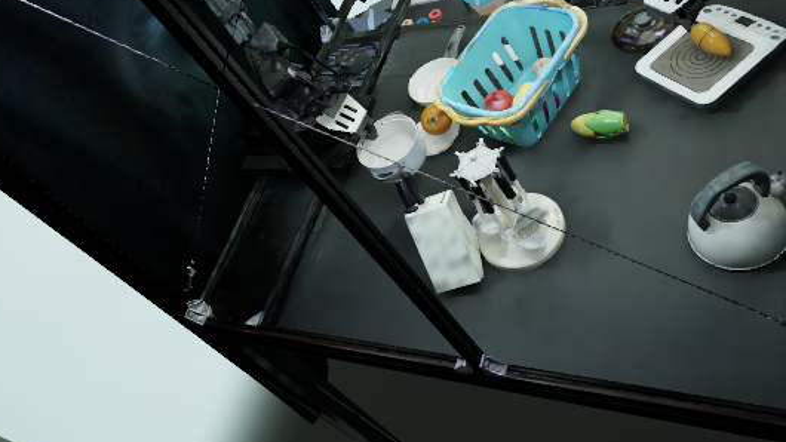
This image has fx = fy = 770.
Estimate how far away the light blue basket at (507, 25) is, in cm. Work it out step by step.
Physical span ≈ 19.2 cm
Edges: (475, 35), (566, 100)
Span in pixels = √((566 − 475)² + (100 − 35)²) = 112 px
Distance = focal length × physical span ÷ span in pixels = 770 × 19.2 ÷ 112 = 132.0 cm
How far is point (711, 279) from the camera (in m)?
1.030
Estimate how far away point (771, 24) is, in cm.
119.5
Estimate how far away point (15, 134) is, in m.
1.206
